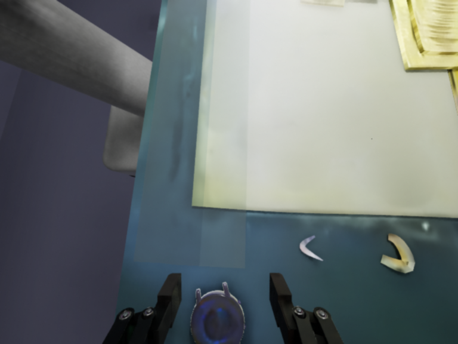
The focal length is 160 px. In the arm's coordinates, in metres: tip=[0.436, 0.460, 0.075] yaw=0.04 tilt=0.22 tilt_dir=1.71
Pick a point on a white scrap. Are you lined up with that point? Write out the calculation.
White scrap: at (309, 253)
Spot straight below the gripper: (228, 257)
Gap right in the image ≈ 0.080 m
Gap up in the image ≈ 0.004 m
Image right, in the arm's axes = (cos(yaw), sin(yaw)) = (cos(0.04), sin(0.04)) = (0.999, 0.040)
Image up, in the arm's axes = (-sin(yaw), cos(yaw)) = (-0.040, 0.999)
Move = gap right · image right + gap up · image up = 0.080 · (0.999, 0.040) + 0.004 · (-0.040, 0.999) = (0.080, 0.007) m
Goal = tip + move = (0.436, 0.460) + (0.080, 0.007) = (0.516, 0.467) m
Distance to move = √(0.080² + 0.007²) = 0.080 m
Lined up (within 0.02 m)? 0.080 ≥ 0.02, so no
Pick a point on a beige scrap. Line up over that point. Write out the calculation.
Beige scrap: at (406, 252)
Spot straight below the gripper: (228, 257)
Gap right in the image ≈ 0.173 m
Gap up in the image ≈ 0.006 m
Image right, in the arm's axes = (cos(yaw), sin(yaw)) = (cos(0.04), sin(0.04)) = (0.999, 0.040)
Image up, in the arm's axes = (-sin(yaw), cos(yaw)) = (-0.040, 0.999)
Move = gap right · image right + gap up · image up = 0.173 · (0.999, 0.040) + 0.006 · (-0.040, 0.999) = (0.173, 0.013) m
Goal = tip + move = (0.436, 0.460) + (0.173, 0.013) = (0.609, 0.473) m
Distance to move = √(0.173² + 0.013²) = 0.173 m
Lined up before moving (within 0.02 m)? 0.173 ≥ 0.02, so no
